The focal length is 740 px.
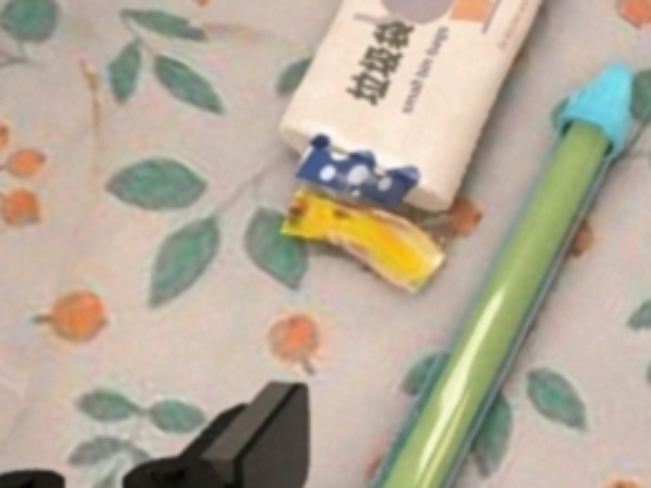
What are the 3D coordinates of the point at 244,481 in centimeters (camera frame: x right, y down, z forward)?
(-1.2, 3.6, 11.6)

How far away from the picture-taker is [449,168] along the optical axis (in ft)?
1.102

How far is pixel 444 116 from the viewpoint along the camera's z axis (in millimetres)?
340

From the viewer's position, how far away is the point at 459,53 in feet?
1.149

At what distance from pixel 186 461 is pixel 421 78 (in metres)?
0.269

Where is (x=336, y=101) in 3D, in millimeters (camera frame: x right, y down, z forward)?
(8, -65, 352)

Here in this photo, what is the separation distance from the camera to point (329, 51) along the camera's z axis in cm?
36.4

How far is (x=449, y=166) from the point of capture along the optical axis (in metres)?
0.336

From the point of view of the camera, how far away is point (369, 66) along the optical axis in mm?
357

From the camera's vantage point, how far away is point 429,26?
36.0 cm

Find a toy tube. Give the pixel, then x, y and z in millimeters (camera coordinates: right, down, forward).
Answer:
(439, 446), at (45, 80, 287)

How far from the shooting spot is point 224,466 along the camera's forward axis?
117mm
